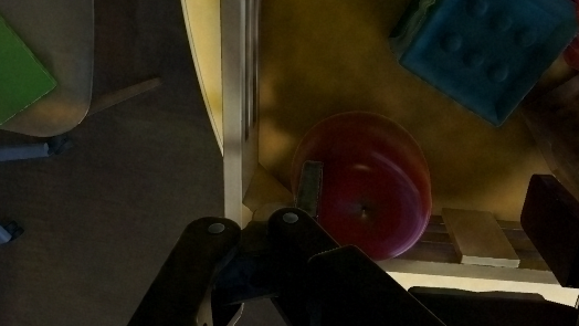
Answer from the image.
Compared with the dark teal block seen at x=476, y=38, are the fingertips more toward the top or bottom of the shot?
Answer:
Bottom.
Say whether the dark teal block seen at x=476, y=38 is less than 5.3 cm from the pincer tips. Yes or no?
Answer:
No.
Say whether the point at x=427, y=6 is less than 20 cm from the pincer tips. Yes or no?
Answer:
Yes.
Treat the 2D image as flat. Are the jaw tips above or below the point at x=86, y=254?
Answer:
Above.
